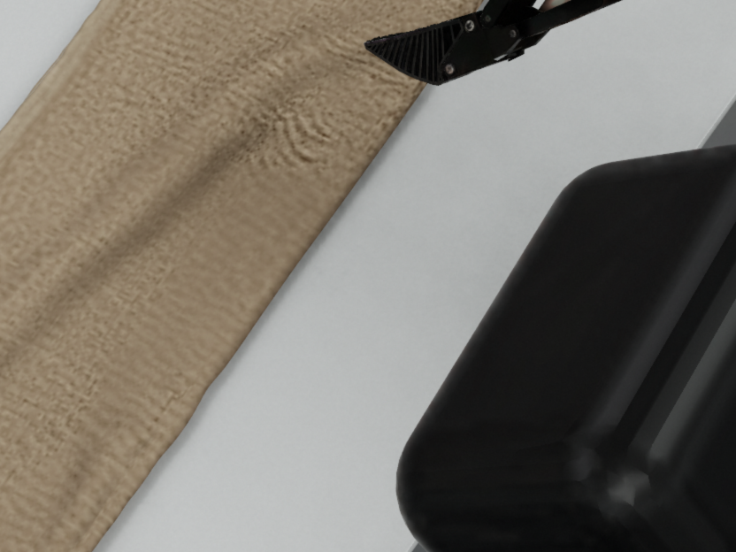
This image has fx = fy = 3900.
depth at the surface at 125,420 - 1.86 metres
nearer the camera, the surface at 519,267 or the surface at 344,40 - the surface at 519,267
the surface at 308,443 depth - 1.86 metres
camera range to the surface at 475,29 - 1.80 metres
direct distance the surface at 344,40–the surface at 308,443 - 0.22 metres
est. distance the surface at 125,420 to the surface at 128,437 - 0.01 metres
